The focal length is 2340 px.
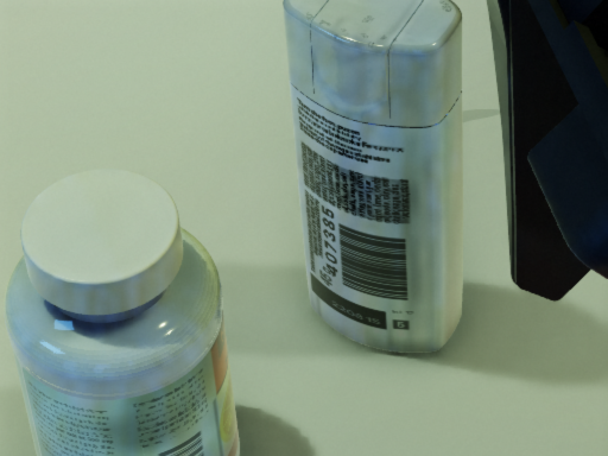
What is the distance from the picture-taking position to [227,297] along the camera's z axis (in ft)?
2.259

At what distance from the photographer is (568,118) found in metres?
0.319

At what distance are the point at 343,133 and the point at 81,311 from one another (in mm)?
88

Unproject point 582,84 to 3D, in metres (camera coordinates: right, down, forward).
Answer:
(0.038, -0.019, 0.317)

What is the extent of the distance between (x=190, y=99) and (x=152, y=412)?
0.180 meters

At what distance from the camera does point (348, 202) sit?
0.629 metres

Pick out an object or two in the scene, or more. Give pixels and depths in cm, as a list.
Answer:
- white container (367, 214): 62.9 cm

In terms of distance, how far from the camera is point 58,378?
582 mm

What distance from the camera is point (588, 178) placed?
0.312 metres

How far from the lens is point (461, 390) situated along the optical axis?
0.660 meters

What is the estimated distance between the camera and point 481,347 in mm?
670

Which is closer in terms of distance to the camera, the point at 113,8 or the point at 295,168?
the point at 295,168

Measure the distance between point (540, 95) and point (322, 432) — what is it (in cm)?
25.0

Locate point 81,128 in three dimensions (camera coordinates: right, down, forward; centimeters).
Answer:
(-7.1, -3.1, 74.1)

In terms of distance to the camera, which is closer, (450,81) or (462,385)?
(450,81)

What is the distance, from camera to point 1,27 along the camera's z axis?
777 millimetres

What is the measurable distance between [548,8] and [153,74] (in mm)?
438
